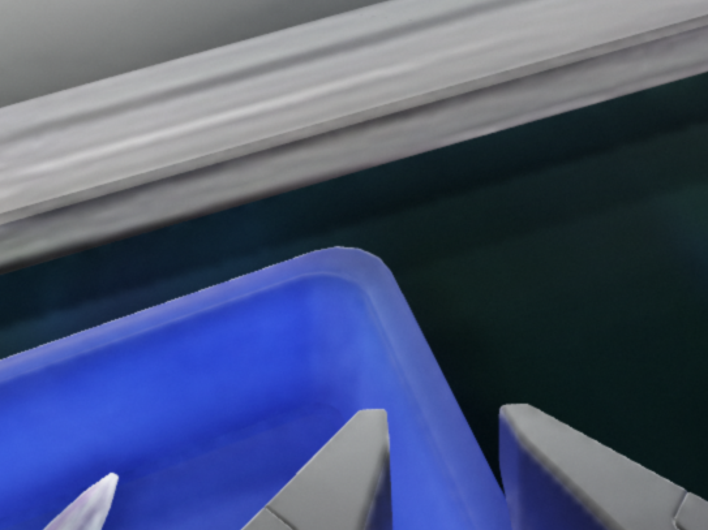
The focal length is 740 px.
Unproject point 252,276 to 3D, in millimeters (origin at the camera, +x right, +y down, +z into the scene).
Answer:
(-23, 3, 164)

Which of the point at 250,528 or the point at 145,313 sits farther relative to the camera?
the point at 145,313

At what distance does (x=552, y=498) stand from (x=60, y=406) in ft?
0.380

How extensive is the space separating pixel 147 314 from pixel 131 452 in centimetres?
3.3

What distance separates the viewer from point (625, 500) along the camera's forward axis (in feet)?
0.234

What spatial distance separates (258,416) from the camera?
17.1 centimetres

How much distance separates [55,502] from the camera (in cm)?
16.5

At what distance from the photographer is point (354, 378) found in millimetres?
164

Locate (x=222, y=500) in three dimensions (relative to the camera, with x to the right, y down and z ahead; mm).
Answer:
(-28, 51, 159)

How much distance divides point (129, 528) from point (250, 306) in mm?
54

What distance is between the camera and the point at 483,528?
117 millimetres

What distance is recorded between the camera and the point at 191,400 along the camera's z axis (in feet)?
0.545

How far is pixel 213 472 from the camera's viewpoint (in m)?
0.165

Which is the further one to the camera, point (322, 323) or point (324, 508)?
point (322, 323)

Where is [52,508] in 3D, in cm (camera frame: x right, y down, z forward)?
(-6.7, 5.4, 16.5)

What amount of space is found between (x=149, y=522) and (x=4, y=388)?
42mm

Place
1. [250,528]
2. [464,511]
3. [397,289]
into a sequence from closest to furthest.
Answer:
[250,528]
[464,511]
[397,289]

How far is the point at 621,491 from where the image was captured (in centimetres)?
7.3

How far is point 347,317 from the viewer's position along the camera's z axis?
0.533 ft

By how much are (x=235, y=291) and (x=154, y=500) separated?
0.049 m

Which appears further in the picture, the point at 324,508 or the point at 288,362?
the point at 288,362

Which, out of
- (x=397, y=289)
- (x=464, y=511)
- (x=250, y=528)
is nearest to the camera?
(x=250, y=528)

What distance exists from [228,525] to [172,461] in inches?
0.86
